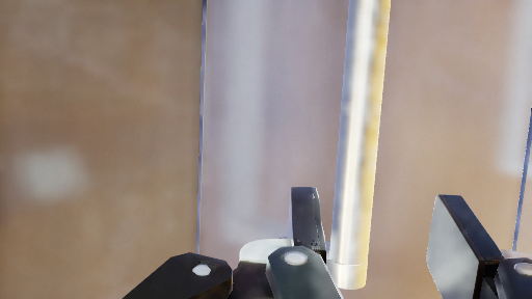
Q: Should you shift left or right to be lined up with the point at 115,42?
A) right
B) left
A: B
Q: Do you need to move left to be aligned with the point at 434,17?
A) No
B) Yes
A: A
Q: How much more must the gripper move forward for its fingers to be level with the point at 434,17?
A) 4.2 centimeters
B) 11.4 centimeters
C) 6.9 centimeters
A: B
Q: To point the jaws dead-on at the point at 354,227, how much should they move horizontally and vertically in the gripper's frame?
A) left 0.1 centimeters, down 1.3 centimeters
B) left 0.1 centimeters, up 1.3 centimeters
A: A
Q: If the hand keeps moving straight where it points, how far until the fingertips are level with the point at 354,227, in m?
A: 0.024 meters
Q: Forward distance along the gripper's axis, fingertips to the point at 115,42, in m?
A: 0.015 meters
